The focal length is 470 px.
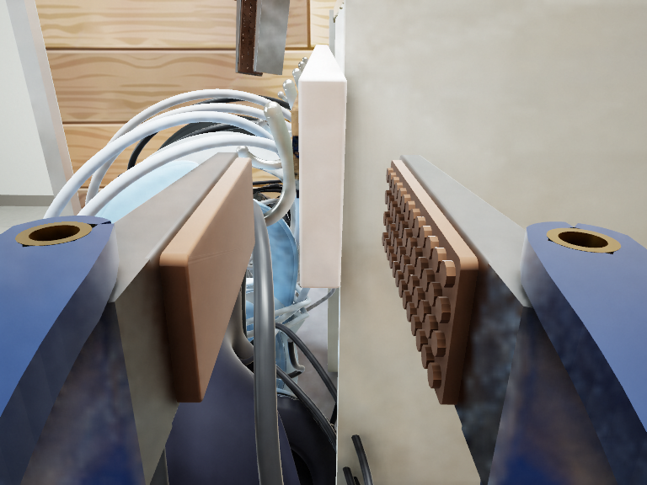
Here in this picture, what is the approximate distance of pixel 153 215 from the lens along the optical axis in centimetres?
6.0

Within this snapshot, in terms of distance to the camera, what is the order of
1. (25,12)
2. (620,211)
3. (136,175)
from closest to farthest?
1. (620,211)
2. (136,175)
3. (25,12)

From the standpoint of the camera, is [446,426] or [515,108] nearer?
[515,108]

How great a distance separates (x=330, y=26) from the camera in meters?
0.424

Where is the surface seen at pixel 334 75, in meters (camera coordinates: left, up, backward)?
(-0.003, 0.044, -0.123)

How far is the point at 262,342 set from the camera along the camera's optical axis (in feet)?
0.366

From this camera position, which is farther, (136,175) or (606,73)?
(136,175)

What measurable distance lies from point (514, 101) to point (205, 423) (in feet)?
0.444

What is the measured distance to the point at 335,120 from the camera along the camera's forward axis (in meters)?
0.121

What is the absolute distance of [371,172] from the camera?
15.6 cm

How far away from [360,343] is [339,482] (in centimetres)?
8.0

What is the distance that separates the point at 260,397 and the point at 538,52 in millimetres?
127

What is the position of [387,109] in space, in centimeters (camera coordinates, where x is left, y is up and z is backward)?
(-2.0, 4.2, -14.8)

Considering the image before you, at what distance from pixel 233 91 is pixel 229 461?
0.248 metres

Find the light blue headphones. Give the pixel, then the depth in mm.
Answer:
[157,174], 241 mm

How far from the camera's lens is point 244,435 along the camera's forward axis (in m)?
0.138

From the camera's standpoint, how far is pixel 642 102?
149 millimetres

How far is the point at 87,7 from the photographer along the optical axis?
79.6 centimetres
